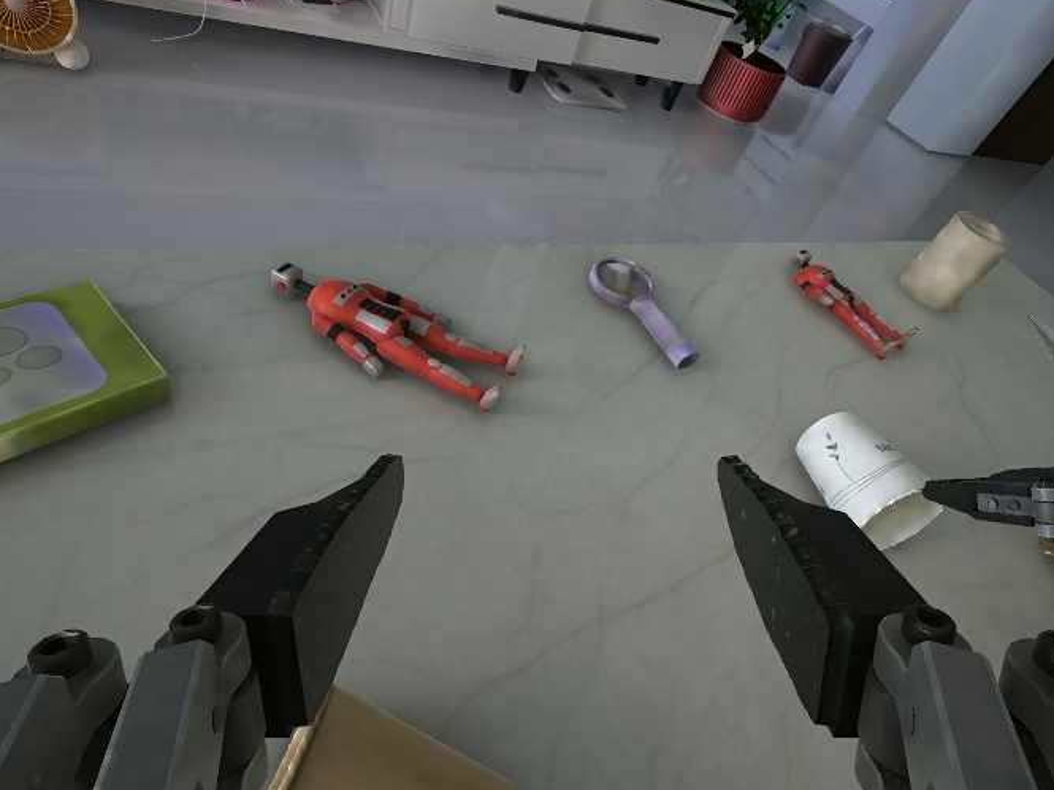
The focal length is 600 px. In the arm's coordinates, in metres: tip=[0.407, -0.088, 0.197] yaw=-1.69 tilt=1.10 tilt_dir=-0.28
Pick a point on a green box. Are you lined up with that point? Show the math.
Green box: at (57, 371)
Spot straight below the gripper: (422, 712)
Error right in the image ≈ -0.216 m
Error up in the image ≈ 0.134 m
Image right, in the arm's axes = (cos(yaw), sin(yaw)) = (cos(-1.69), sin(-1.69)) = (-0.119, -0.993)
Image up, in the arm's axes = (-sin(yaw), cos(yaw)) = (0.993, -0.119)
Move = error right × image right + error up × image up = -0.216 × (-0.119, -0.993) + 0.134 × (0.993, -0.119) = (0.159, 0.199) m
Goal = tip + move = (0.407, -0.088) + (0.159, 0.199) = (0.566, 0.111) m
Length of the move = √(0.159² + 0.199²) = 0.255 m
Lined up (within 0.02 m)? 0.255 ≥ 0.02, so no
